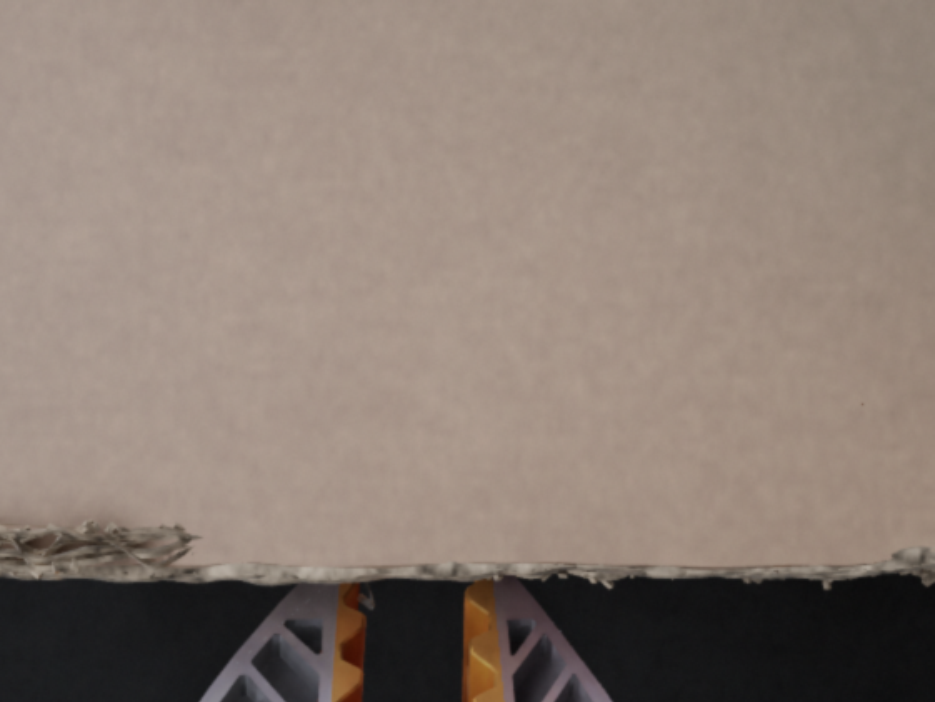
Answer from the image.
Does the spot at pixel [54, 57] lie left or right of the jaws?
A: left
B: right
A
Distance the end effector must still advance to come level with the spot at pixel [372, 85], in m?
0.007 metres.
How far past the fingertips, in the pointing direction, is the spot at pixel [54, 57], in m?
0.009 metres.
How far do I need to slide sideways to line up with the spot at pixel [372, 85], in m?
0.004 metres to the left.
